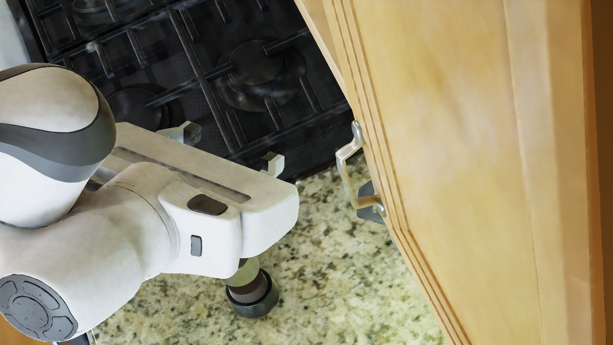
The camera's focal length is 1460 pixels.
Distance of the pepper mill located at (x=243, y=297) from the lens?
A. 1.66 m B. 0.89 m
A
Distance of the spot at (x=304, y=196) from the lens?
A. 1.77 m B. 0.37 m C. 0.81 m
A
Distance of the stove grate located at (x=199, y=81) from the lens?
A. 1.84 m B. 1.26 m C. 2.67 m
A
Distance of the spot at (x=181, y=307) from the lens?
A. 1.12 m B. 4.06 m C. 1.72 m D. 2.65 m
C
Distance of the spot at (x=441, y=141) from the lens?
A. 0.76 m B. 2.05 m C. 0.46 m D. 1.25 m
A
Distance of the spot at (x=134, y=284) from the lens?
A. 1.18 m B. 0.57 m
A
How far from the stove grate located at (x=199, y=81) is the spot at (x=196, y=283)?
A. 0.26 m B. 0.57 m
A
